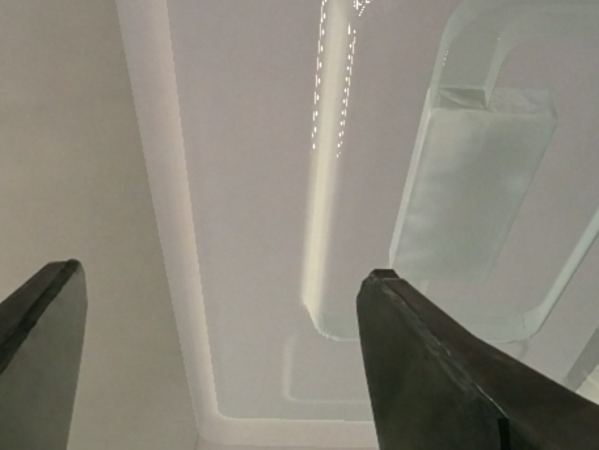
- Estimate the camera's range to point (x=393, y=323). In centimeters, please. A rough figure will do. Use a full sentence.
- The camera is separated from point (x=393, y=323) by 12 centimeters.
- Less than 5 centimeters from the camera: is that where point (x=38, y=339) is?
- no
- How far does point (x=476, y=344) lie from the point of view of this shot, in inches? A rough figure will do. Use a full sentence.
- The depth of point (x=476, y=344) is 4 inches.
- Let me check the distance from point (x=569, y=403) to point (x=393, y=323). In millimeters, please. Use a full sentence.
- In the real scene, point (x=569, y=403) and point (x=393, y=323) are separated by 39 millimeters, point to point.
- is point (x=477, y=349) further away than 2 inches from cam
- yes
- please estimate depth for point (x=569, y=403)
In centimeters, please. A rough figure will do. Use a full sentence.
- In this image, the depth of point (x=569, y=403) is roughly 9 centimeters.
